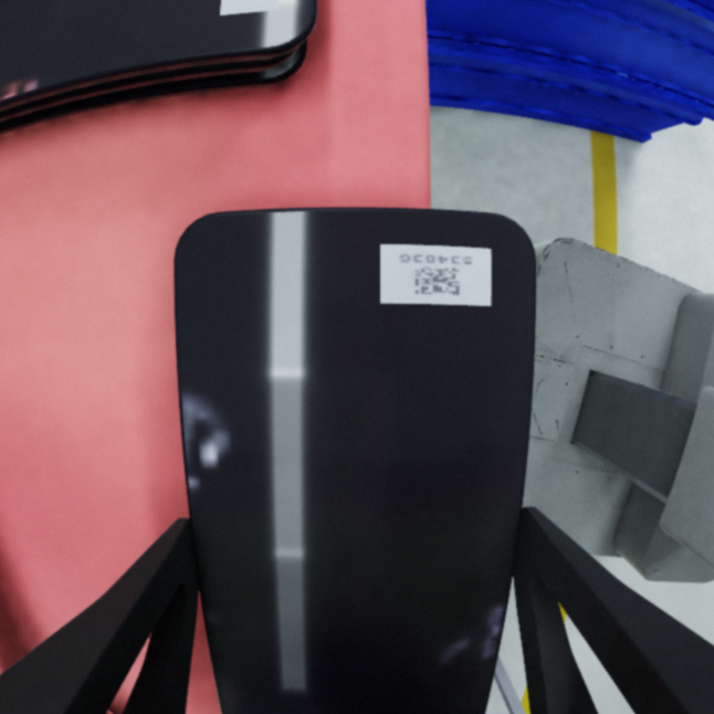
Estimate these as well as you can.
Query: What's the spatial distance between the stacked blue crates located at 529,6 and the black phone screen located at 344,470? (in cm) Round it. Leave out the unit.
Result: 67
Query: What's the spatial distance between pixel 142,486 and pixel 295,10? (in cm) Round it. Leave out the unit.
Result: 12
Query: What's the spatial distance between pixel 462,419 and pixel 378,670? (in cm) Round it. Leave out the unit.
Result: 7
